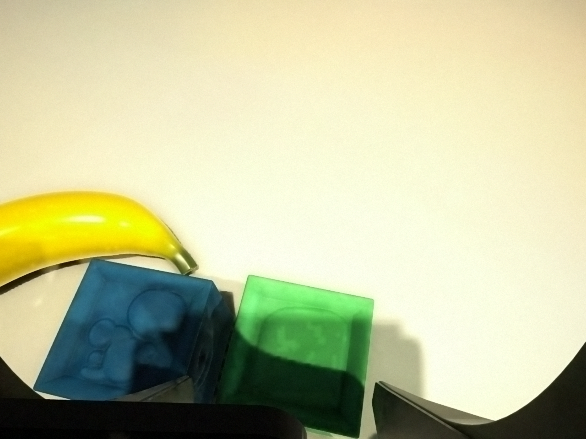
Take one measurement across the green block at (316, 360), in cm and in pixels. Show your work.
True size ≈ 5.4 cm
Opposite edges: (229, 343), (366, 371)
Size in the image = √((366 - 229)² + (371 - 343)²) = 140 px
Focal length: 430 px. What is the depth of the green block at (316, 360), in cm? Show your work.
Depth = focal length × true size / size in the image = 430 × 5.4 / 140 = 16.6 cm
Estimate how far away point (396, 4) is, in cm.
34.8
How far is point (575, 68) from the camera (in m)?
0.33
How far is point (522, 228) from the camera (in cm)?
26.1
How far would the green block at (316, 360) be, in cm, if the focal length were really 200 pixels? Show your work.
Depth = focal length × true size / size in the image = 200 × 5.4 / 140 = 7.7 cm
